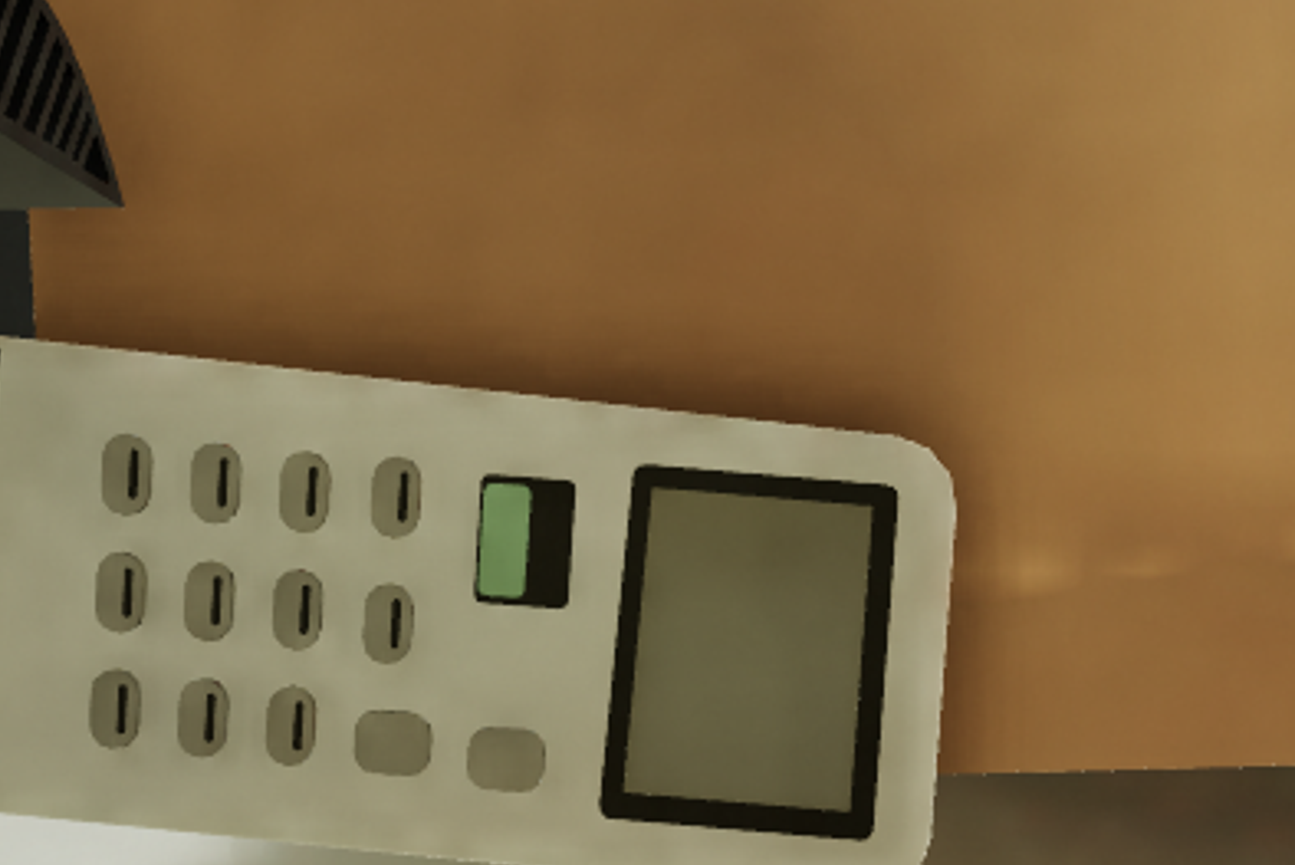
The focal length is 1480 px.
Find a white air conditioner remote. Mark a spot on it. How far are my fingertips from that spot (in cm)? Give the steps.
Where the fingertips would meet: pixel (88, 576), depth ≈ 17.8 cm
White air conditioner remote: pixel (537, 587), depth ≈ 17.2 cm
Ahead = object depth − fingertip depth = 17.2 − 17.8 = -0.6 cm
Right of the fingertips ≈ 5.5 cm
Down from the fingertips ≈ 0.1 cm
Distance = √(ahead² + right² + down²) = √((-0.6)² + 5.5² + 0.1²) = 5.5 cm
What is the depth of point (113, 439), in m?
0.170
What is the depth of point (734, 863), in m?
0.175
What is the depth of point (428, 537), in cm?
17.2
